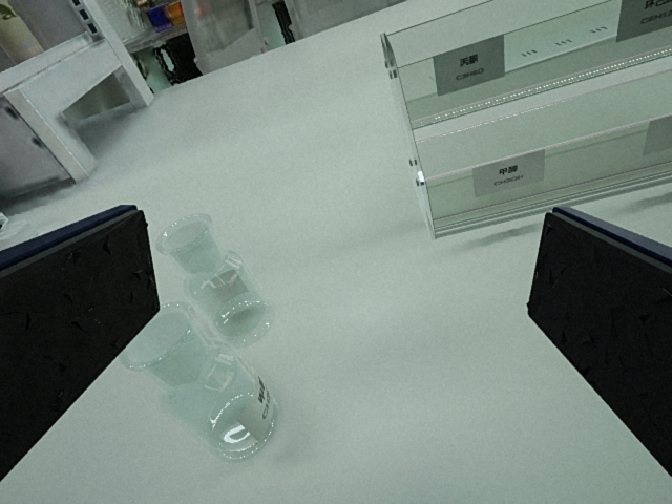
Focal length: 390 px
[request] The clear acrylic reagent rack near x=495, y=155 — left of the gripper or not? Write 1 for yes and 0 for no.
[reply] 0
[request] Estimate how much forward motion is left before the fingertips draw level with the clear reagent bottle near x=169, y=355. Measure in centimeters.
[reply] Approximately 4.9 centimeters.
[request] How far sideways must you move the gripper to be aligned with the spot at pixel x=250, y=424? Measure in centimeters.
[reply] 4.6 centimeters left, more or less.
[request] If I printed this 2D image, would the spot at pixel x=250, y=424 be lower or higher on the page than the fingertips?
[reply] The spot at pixel x=250, y=424 is lower in the 2D image.
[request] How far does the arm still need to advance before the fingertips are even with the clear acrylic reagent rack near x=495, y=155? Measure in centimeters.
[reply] 23.9 centimeters forward.
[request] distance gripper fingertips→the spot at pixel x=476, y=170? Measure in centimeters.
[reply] Approximately 20.1 centimeters.
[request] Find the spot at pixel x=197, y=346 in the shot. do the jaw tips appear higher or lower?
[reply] In the shot, the jaw tips appear higher than the spot at pixel x=197, y=346.
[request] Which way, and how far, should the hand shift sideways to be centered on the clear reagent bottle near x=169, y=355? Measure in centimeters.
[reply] About 7.0 centimeters left.
